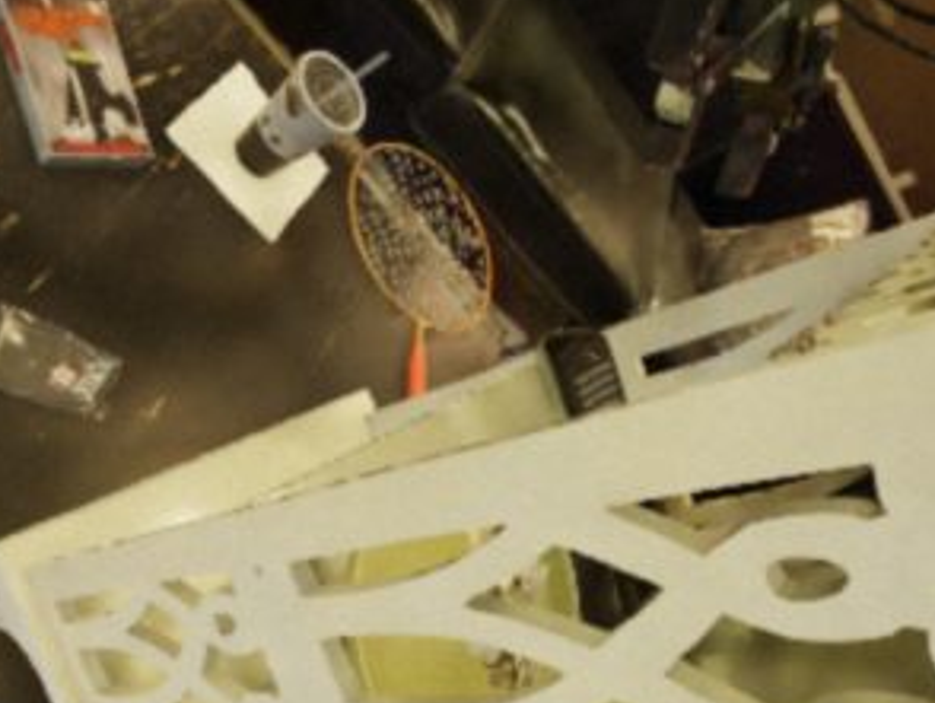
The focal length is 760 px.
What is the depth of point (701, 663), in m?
0.522
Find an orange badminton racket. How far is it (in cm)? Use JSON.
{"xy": [421, 386], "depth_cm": 102.8}
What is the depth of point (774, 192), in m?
1.847
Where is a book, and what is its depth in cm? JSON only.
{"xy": [93, 90], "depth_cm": 77.6}
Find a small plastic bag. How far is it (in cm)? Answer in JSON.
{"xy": [30, 361], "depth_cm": 68.7}
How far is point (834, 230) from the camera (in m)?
1.755
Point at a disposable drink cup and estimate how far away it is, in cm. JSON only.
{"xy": [265, 157], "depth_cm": 89.7}
